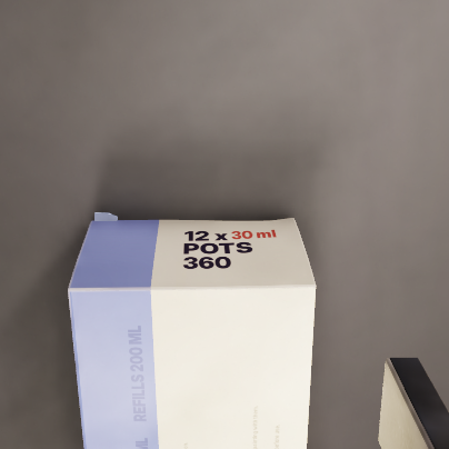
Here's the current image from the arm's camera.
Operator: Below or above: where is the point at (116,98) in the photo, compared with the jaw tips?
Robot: Above
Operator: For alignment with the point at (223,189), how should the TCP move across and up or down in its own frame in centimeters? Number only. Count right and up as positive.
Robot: [1.1, 1.8]
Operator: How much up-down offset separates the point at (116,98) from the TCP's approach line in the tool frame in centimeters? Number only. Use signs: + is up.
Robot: 5.0
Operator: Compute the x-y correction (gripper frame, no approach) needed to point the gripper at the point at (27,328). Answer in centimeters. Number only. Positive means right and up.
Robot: [-6.2, -3.8]
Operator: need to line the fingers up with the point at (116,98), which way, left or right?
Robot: left
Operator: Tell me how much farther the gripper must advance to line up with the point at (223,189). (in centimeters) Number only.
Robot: 8.0
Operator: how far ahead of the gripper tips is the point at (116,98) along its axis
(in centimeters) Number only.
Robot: 7.6
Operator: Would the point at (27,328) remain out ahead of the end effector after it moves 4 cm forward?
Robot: Yes
